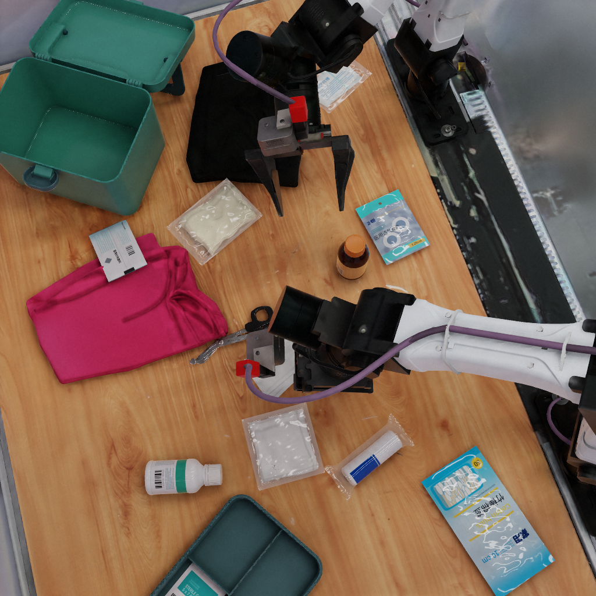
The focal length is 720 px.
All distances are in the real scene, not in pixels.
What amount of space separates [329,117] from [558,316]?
1.535 ft

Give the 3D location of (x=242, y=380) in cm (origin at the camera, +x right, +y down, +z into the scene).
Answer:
(-8.0, 11.9, 103.5)

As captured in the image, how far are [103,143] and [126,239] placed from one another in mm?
176

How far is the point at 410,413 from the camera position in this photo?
101.8cm

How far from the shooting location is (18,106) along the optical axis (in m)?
1.087

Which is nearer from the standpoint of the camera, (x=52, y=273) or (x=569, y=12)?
(x=52, y=273)

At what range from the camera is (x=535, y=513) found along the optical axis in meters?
0.976

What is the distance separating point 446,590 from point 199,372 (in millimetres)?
446

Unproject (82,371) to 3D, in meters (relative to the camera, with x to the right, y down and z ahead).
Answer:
(-0.305, 0.103, 1.023)

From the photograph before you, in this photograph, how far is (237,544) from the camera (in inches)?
38.13

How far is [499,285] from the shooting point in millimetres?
1069

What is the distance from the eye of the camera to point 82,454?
1008mm

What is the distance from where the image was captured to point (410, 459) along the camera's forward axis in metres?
0.999

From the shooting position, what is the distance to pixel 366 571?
958mm

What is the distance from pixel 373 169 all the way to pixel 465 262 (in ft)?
0.670

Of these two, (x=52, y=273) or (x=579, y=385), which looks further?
(x=52, y=273)

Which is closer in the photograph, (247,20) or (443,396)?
(443,396)
